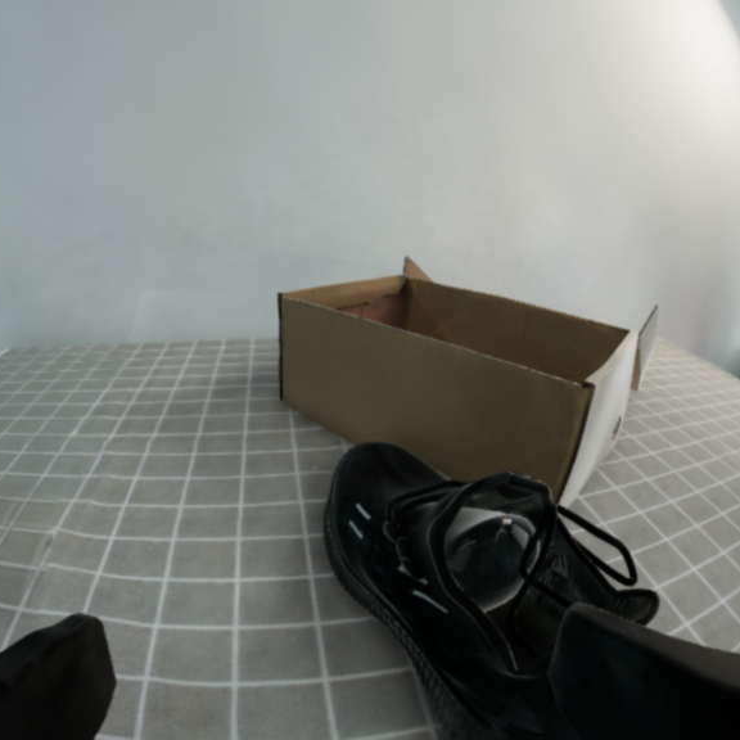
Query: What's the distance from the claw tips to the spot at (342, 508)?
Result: 20.2 cm.
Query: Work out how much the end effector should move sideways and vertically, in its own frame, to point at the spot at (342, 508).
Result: Right by 1.6 cm, down by 3.3 cm.
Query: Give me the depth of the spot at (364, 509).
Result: 25.4 cm.
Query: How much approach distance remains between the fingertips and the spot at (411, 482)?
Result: 19.4 cm.
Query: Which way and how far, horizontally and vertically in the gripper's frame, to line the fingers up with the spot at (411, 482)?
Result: Right by 6.0 cm, down by 1.5 cm.
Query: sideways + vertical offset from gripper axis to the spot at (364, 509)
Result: Right by 2.8 cm, down by 2.7 cm.
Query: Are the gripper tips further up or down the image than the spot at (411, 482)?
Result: Down.
